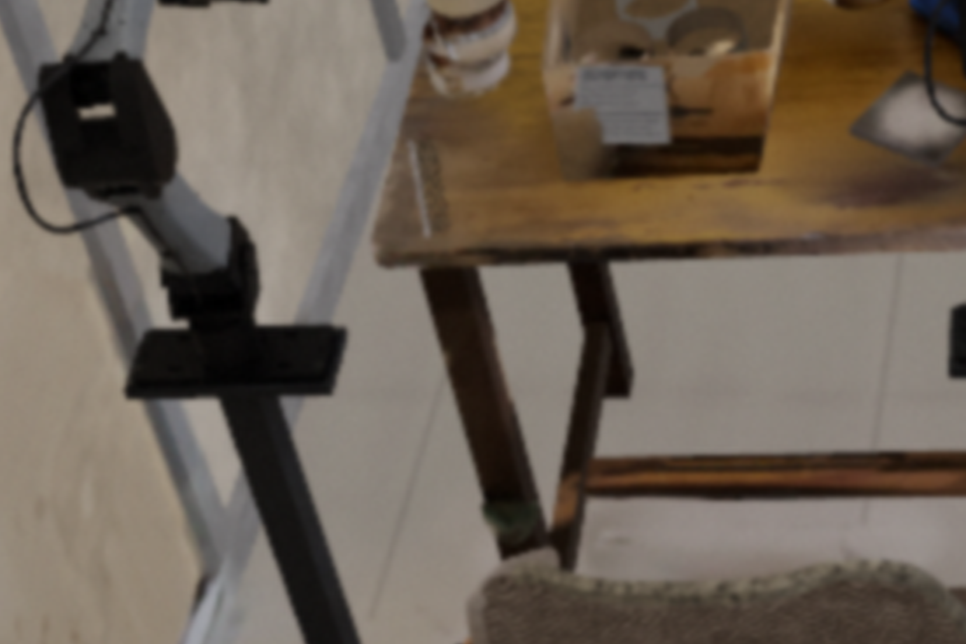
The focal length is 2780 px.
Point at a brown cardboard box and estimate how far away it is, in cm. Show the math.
Pixel: (645, 127)
Endpoints: (546, 35), (787, 35)
Span in the image = 787 − 546 = 241 px
Physical span ≈ 25.6 cm
Depth = focal length × physical span ÷ span in the image = 2780 × 25.6 ÷ 241 = 295.3 cm
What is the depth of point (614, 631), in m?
2.28
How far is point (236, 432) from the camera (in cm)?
275.0
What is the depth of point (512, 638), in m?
2.36
